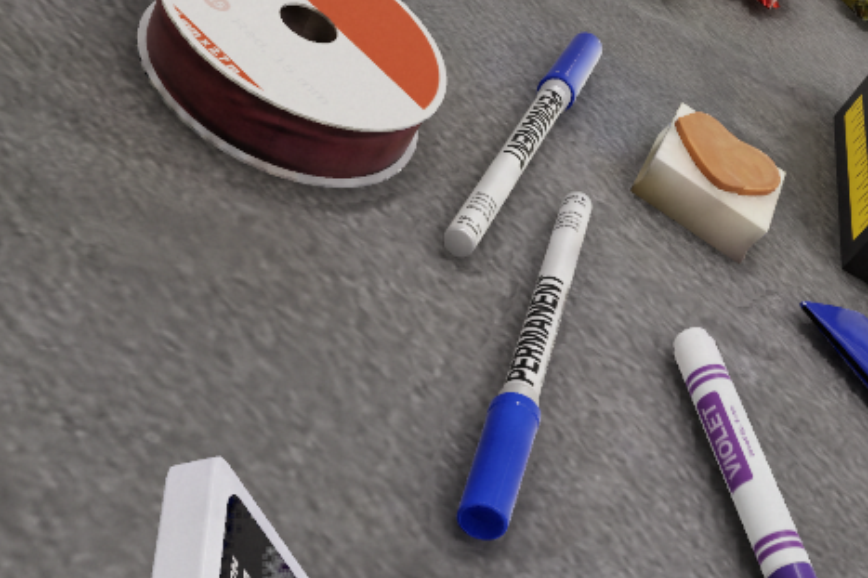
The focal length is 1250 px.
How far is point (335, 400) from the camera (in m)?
0.341
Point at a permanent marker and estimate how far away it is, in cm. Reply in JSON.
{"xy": [478, 218], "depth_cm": 40.4}
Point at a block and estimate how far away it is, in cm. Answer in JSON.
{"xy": [675, 183], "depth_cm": 47.2}
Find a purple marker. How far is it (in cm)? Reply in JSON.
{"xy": [742, 482], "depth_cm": 38.3}
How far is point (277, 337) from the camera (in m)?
0.346
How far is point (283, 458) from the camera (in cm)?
32.0
